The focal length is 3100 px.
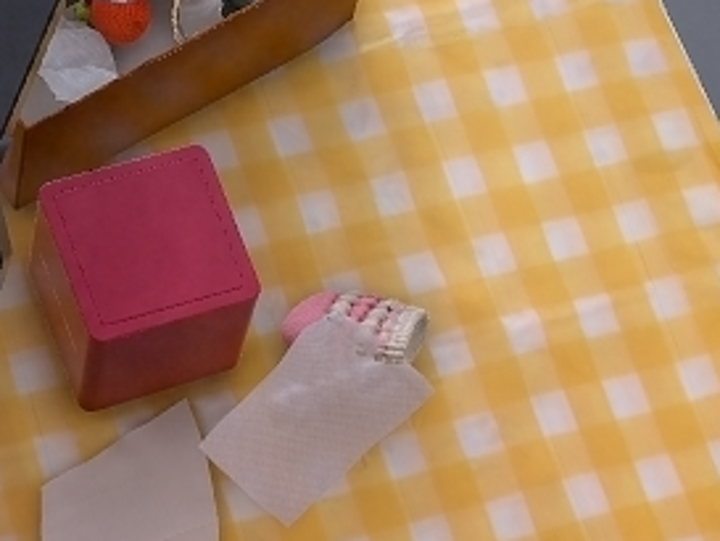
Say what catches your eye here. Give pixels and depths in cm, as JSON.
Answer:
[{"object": "red square tub", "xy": [212, 352], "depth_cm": 203.5}, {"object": "white rectangular sheet", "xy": [288, 473], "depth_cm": 203.5}]

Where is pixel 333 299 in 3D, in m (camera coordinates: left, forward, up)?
(0.018, 2.084, -0.019)

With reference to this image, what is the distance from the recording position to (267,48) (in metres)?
2.142

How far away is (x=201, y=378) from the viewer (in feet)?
6.791

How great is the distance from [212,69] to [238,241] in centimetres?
16.7

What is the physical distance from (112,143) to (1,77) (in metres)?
0.400

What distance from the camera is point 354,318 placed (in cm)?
205.5

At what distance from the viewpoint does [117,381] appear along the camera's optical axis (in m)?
2.017

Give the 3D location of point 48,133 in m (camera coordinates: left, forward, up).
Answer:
(0.203, 2.028, 0.090)

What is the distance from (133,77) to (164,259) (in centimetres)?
13.7

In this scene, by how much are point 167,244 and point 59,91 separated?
14.6 centimetres

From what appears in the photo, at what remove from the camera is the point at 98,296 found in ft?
6.437

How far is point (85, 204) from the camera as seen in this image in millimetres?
1988

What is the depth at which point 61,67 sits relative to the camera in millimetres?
2088

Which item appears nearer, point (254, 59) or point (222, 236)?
point (222, 236)

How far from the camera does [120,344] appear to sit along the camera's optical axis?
1.965 metres
